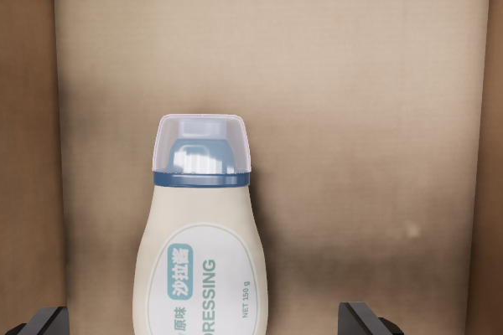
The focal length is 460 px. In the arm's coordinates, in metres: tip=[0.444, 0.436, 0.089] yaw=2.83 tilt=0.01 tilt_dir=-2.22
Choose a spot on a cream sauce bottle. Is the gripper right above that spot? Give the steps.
Cream sauce bottle: pixel (203, 252)
Spot straight below the gripper: (204, 253)
Error right in the image: about 0.000 m
Error up in the image: about 0.001 m
Image right, in the arm's axes = (cos(yaw), sin(yaw)) = (cos(2.83), sin(2.83)) = (-0.952, 0.307)
Image up, in the arm's axes = (-sin(yaw), cos(yaw)) = (-0.307, -0.952)
Move = error right * image right + error up * image up = 0.000 * (-0.952, 0.307) + 0.001 * (-0.307, -0.952) = (0.000, -0.001) m
Goal = tip + move = (0.444, 0.436) + (0.000, -0.001) = (0.444, 0.435) m
Length of the move = sqrt(0.000^2 + (-0.001)^2) = 0.001 m
Lined up (within 0.02 m)? 0.001 < 0.02, so yes
